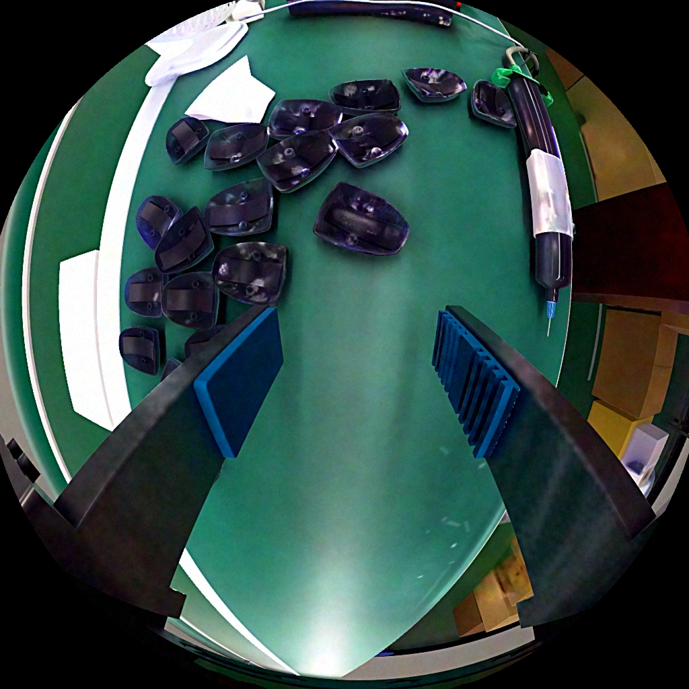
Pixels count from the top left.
Distance from camera: which is greater, the point at (266, 408) or the point at (218, 325)? the point at (266, 408)
Give the depth of the dark curved shell near (377, 229) relative to the camera. 12.4 centimeters
camera to the point at (209, 140) longer than camera to the point at (186, 184)? Reply YES or NO. NO
Give me the range from the camera to the glue dispenser rod near (547, 175). 9.2 centimeters
